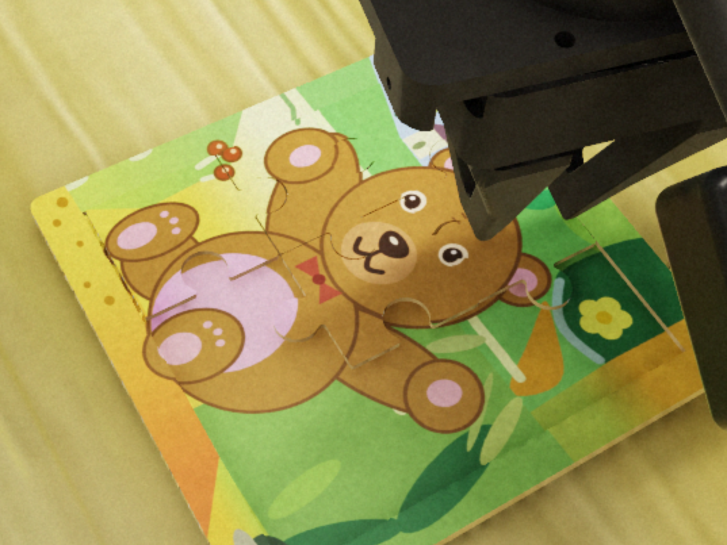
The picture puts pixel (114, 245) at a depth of 33.7 cm.
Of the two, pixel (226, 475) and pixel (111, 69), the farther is pixel (111, 69).
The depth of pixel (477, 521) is 29.9 cm.
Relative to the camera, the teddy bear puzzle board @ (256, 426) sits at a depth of 31.2 cm.
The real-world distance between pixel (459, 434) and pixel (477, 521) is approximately 2.4 cm.
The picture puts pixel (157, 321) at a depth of 32.7 cm.
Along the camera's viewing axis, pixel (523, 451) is 30.8 cm out.
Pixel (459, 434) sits 31.2 cm from the camera.
